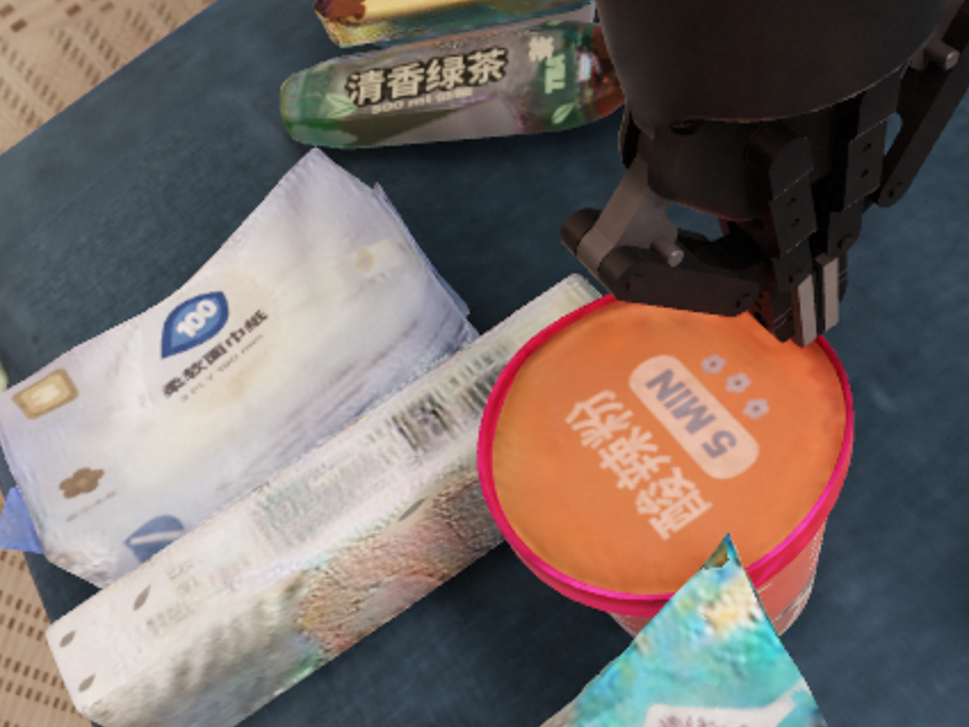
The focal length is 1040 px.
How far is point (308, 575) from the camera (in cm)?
41.6
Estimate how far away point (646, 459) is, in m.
0.34
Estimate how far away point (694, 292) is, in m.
0.27
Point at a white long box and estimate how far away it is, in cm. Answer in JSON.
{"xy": [368, 557], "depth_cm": 42.4}
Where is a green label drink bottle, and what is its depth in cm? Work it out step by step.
Position in the image: (484, 94)
Endpoints: (441, 39), (458, 138)
Span in pixels = sqrt((458 - 441)**2 + (138 - 39)**2) = 100 px
Physical span ~ 5.3 cm
Depth = focal length * physical span / span in pixels = 1040 * 5.3 / 100 = 55.1 cm
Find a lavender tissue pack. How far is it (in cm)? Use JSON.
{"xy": [352, 274], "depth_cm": 44.4}
